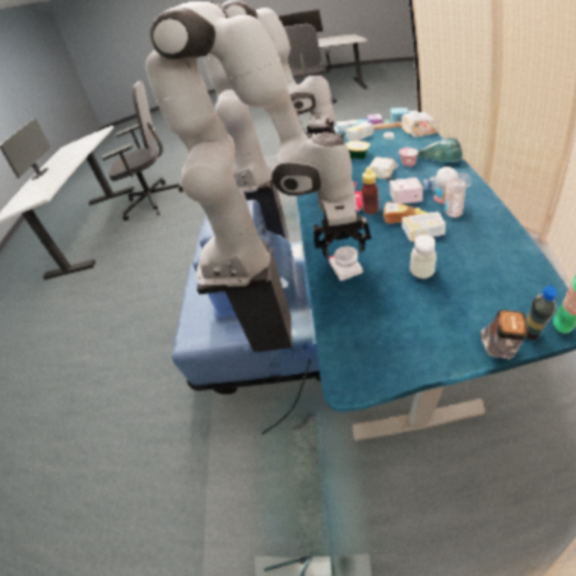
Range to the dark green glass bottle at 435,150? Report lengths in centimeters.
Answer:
around 123 cm
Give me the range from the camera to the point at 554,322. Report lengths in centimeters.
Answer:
around 69 cm
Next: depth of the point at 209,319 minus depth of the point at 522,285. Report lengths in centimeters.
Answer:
around 61 cm
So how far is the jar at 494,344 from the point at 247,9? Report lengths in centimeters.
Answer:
around 113 cm
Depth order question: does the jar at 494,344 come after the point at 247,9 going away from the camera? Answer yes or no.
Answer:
no
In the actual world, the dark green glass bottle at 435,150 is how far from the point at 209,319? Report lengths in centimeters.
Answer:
around 112 cm
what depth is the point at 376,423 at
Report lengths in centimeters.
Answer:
around 136 cm
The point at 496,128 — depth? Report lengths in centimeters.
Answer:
around 168 cm
